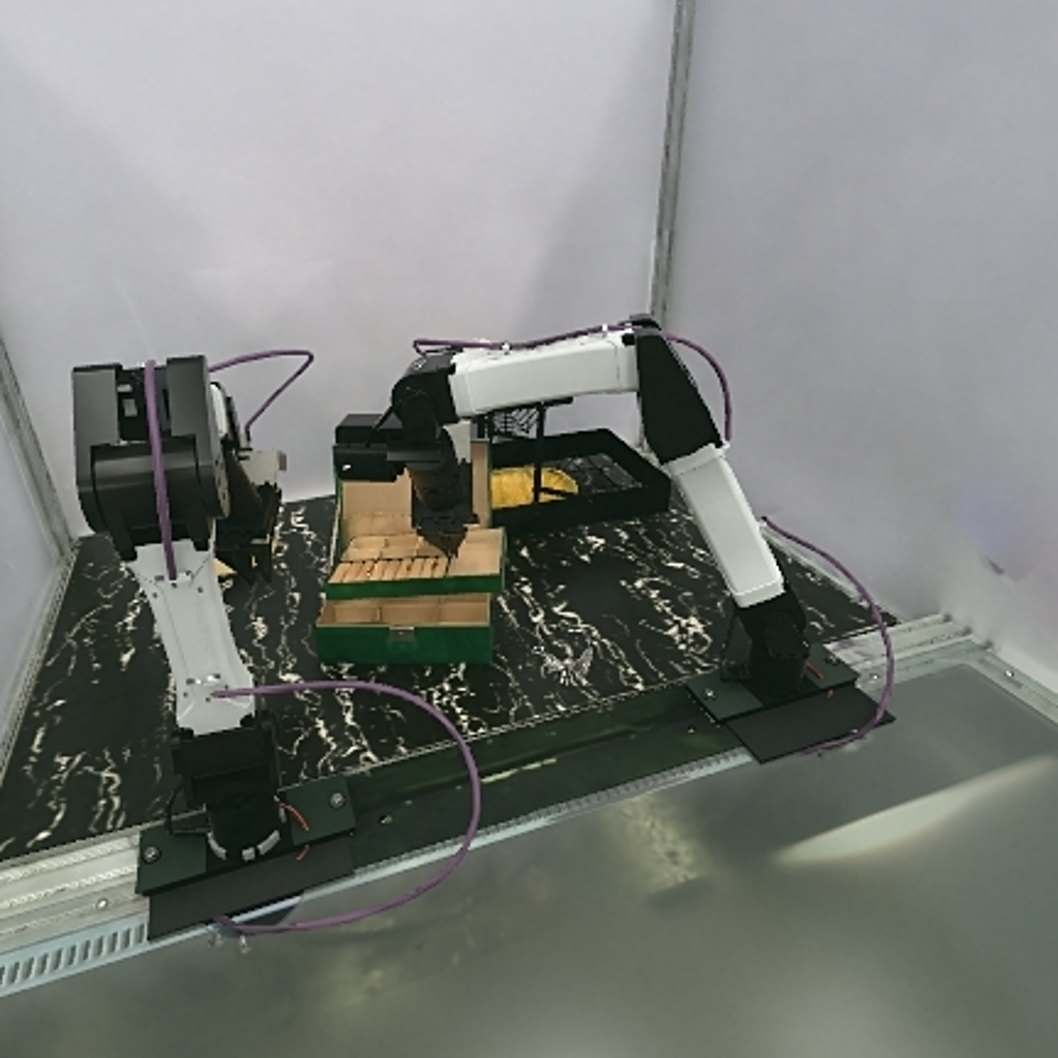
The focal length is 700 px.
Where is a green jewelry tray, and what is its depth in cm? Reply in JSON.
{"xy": [385, 554], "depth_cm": 93.1}
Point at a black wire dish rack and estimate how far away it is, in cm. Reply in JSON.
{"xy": [537, 513], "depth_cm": 114.1}
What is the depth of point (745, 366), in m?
1.235
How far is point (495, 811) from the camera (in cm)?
69.9
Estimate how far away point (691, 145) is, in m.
1.262
